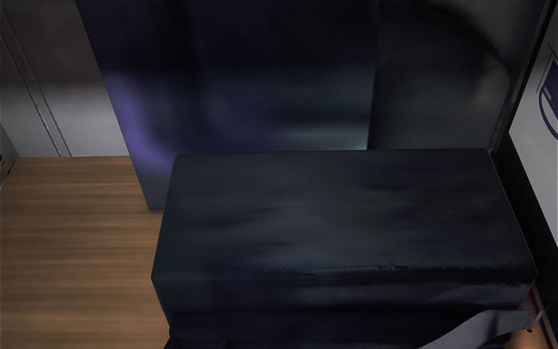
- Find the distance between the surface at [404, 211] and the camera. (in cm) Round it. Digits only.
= 69
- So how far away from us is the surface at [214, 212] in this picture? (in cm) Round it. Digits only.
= 71
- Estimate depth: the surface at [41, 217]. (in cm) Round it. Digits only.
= 97
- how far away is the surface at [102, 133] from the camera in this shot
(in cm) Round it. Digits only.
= 106
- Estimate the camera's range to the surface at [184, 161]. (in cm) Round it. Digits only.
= 78
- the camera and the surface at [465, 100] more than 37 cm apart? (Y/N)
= Y
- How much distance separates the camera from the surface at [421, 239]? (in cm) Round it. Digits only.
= 66
